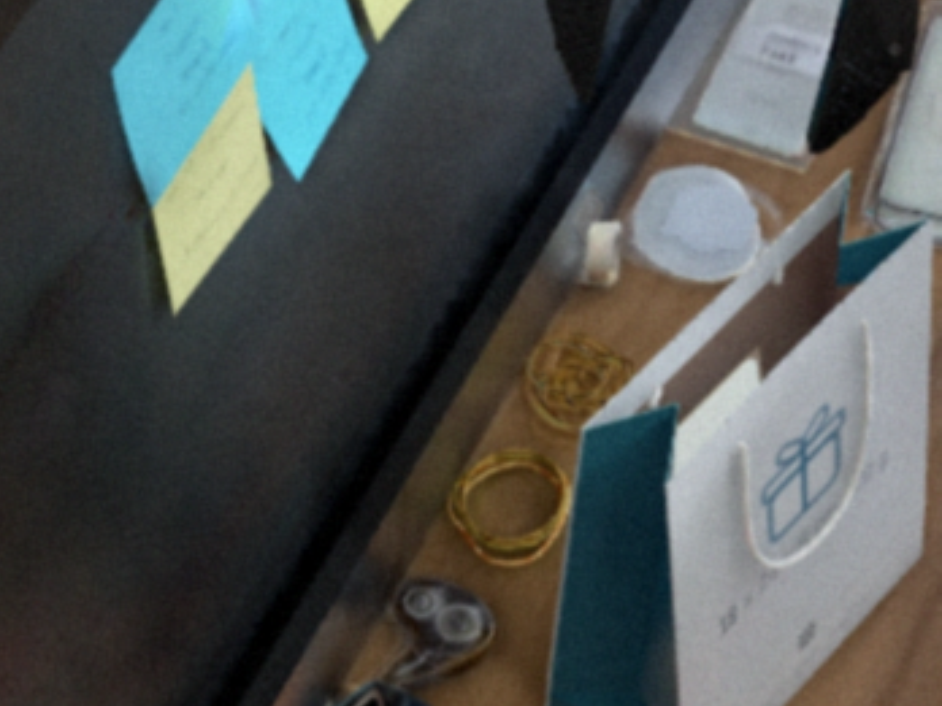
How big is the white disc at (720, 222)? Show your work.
Actual size: about 4.2 cm
Endpoints: (677, 201), (749, 237)
Size in the image = sqrt((749 - 677)^2 + (237 - 201)^2) = 80 px
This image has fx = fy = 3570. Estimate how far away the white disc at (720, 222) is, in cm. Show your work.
Distance = focal length * actual size / size in the image = 3570 * 4.2 / 80 = 187.4 cm
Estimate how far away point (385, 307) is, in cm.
166.8
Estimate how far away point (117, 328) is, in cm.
138.1
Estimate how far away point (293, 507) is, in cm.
164.2
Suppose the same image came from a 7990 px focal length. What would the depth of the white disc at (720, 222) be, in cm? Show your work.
Distance = focal length * actual size / size in the image = 7990 * 4.2 / 80 = 419.5 cm
